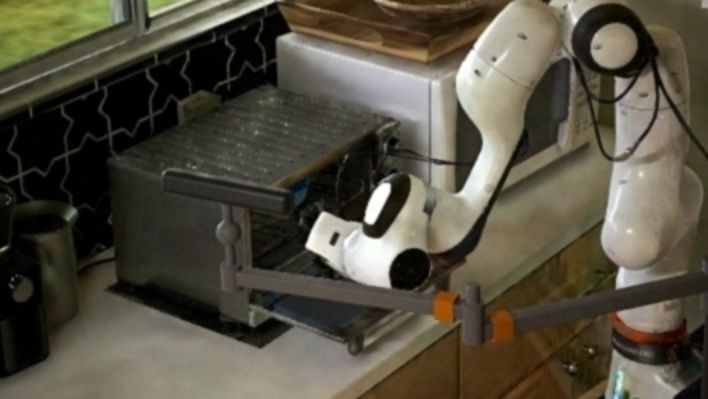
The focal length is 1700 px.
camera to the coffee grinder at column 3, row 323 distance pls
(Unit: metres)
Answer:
2.65
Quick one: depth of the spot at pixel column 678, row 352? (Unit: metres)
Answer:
2.64
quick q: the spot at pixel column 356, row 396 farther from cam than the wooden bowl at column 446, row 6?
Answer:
nope
